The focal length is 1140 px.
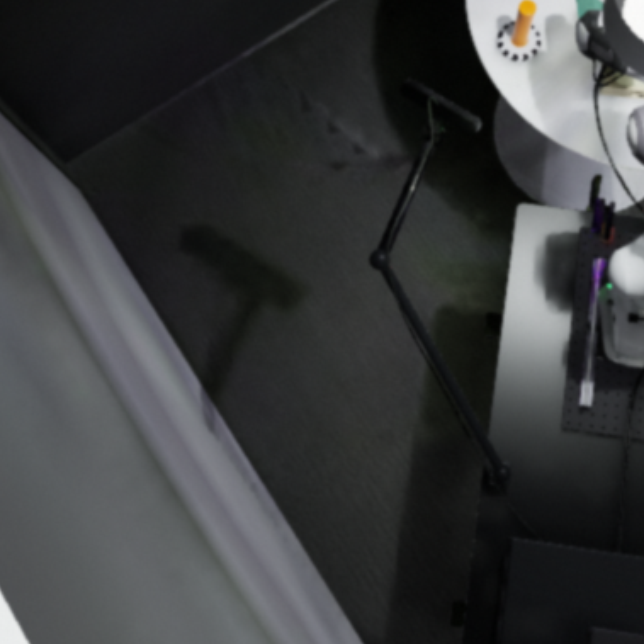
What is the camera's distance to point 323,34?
3.84m

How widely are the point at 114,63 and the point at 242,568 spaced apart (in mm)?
1741

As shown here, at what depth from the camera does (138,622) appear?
1.34 m

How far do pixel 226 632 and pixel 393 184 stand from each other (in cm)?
221.0

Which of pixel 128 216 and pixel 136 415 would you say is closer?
pixel 136 415

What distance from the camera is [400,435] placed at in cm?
360.8

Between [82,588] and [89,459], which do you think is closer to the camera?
[82,588]

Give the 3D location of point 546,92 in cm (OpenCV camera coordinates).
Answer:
(53.2, -54.4, 265.4)

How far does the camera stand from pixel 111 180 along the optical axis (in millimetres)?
3801

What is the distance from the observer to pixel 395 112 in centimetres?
377.8

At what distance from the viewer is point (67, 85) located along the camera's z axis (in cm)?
332.8

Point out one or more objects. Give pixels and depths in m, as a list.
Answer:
- toy (515, 34): 2.602 m

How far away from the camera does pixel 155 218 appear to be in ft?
12.37

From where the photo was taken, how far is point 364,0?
384.9 cm

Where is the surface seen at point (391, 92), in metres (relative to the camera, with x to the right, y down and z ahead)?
(0.235, -0.775, 3.790)

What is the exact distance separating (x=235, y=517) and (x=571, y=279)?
3.037 ft

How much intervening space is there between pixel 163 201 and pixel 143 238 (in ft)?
0.47

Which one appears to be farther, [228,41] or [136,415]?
[228,41]
